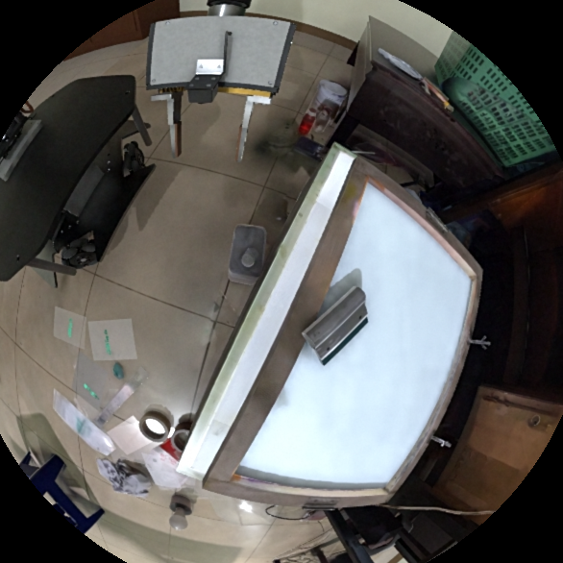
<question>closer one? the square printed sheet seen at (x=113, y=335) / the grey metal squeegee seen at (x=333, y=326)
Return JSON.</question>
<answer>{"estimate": "grey metal squeegee"}</answer>
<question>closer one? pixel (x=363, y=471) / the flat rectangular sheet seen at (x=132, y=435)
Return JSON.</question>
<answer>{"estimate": "pixel (x=363, y=471)"}</answer>
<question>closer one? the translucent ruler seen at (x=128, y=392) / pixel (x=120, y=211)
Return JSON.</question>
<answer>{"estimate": "pixel (x=120, y=211)"}</answer>
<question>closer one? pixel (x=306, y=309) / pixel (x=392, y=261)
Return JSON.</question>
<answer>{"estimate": "pixel (x=306, y=309)"}</answer>
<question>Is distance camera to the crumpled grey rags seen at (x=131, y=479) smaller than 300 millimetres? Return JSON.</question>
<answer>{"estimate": false}</answer>
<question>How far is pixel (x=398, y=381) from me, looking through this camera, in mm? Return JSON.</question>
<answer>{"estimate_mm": 368}</answer>
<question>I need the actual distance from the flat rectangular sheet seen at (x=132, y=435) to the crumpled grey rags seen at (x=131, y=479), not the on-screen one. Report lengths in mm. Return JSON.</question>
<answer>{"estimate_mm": 181}</answer>
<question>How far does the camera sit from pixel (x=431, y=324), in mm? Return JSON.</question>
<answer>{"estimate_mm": 401}</answer>
